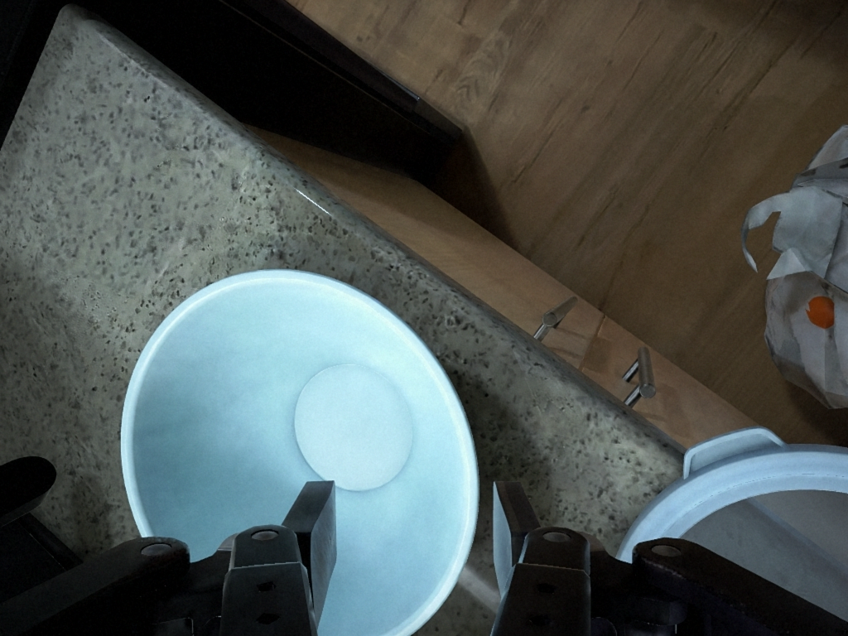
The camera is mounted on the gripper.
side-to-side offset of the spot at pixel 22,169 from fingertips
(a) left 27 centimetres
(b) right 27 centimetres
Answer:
a
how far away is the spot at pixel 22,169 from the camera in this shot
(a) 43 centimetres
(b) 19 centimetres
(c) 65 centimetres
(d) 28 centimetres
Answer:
a
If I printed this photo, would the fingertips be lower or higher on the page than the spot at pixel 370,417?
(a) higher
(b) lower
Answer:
b
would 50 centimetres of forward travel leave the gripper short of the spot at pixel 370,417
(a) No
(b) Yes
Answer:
a
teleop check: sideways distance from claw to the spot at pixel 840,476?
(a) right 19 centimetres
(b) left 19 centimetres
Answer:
a
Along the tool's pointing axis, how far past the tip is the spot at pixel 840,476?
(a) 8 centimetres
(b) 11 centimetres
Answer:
b
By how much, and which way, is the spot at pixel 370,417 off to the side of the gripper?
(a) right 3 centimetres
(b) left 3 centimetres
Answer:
b
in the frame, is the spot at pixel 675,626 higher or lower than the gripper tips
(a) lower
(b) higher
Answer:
a
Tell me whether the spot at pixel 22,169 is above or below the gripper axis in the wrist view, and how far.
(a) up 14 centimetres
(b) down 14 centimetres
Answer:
a
